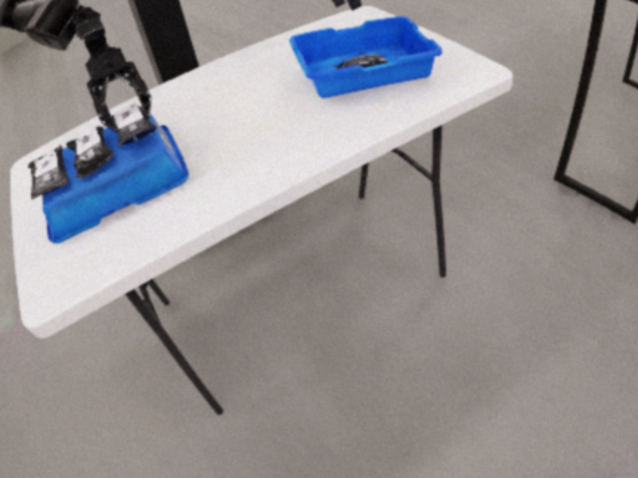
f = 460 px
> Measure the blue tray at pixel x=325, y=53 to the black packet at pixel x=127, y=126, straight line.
55.1 centimeters
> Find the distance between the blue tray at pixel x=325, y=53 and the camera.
110.6 centimeters
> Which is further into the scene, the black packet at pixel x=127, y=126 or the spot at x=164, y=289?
The spot at x=164, y=289
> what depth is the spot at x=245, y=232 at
179.4 centimeters
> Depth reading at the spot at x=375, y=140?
87.4 centimeters
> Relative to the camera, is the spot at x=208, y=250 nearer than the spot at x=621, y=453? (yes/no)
No
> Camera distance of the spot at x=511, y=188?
177.5 centimeters
